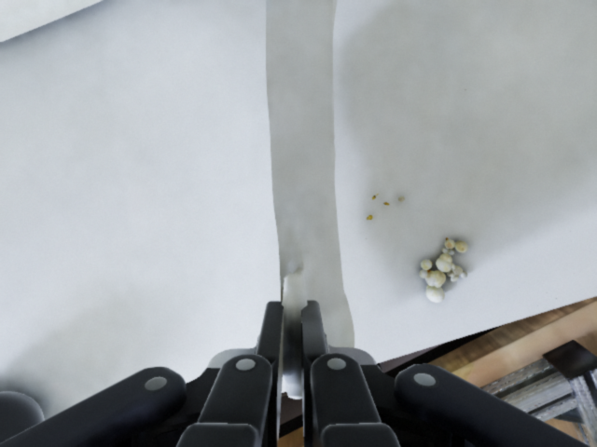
<question>Depth to the spot at pixel [475, 381], please. In millimeters, please.</question>
<answer>383 mm</answer>
<question>If I'm looking through this camera, how far away is the spot at pixel [474, 238]? In millimeters, please.</question>
<answer>337 mm</answer>
<question>How far is the spot at pixel [121, 0] from where the picture was taken? In millimeters, please.</question>
<answer>268 mm</answer>
<question>Which of the two, the spot at pixel [588, 56] or the spot at pixel [92, 418], is further from the camera?</question>
<answer>the spot at pixel [588, 56]</answer>
<question>Say how far the spot at pixel [595, 439] is from the spot at pixel [92, 418]. In millimeters, please.</question>
<answer>511 mm</answer>
<question>Can you see whether the spot at pixel [212, 98] or the spot at pixel [595, 439] is farther from the camera?</question>
<answer>the spot at pixel [595, 439]</answer>
